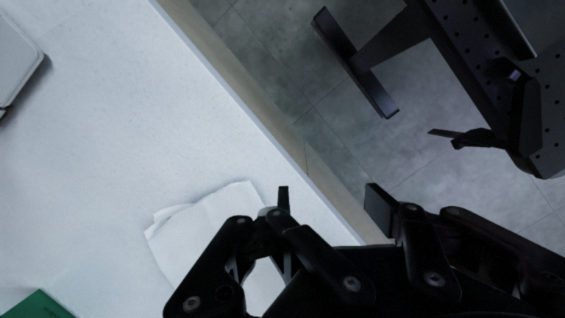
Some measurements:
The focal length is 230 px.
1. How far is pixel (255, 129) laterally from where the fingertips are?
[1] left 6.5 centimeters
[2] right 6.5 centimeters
1
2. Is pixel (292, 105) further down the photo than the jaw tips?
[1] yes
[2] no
2
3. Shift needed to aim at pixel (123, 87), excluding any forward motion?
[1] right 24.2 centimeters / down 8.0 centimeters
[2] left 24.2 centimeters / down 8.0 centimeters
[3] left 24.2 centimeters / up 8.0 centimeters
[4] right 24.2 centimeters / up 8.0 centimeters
3
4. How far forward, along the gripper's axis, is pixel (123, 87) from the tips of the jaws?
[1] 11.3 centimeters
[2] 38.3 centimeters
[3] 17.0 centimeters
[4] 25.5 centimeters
3
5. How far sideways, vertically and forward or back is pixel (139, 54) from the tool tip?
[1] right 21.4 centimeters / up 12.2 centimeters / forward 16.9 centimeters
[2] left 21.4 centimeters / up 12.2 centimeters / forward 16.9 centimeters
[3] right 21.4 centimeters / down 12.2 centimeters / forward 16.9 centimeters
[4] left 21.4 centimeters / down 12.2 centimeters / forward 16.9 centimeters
2
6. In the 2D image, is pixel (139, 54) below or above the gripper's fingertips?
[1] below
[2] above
2
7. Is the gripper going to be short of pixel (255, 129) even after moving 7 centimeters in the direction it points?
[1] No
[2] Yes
2
